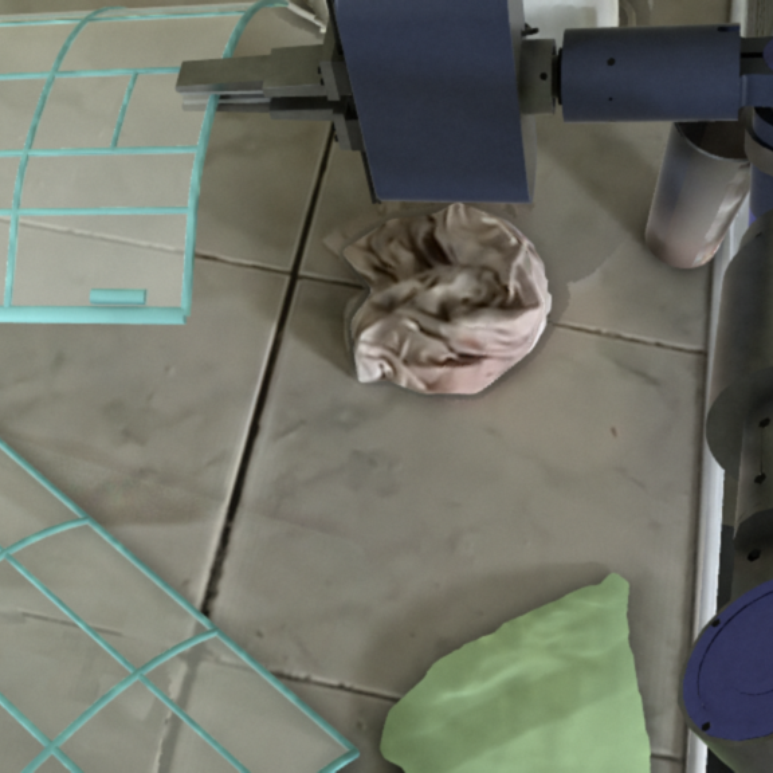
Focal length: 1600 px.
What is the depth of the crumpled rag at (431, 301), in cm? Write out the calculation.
Real size ≈ 11.2 cm
Edges: (359, 308), (547, 290)
Size in pixels = √((547 − 359)² + (308 − 290)²) = 189 px
Depth = focal length × real size / size in pixels = 1600 × 11.2 / 189 = 94.8 cm
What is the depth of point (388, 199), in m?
0.864
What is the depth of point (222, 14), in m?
0.894
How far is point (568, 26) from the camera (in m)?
1.040
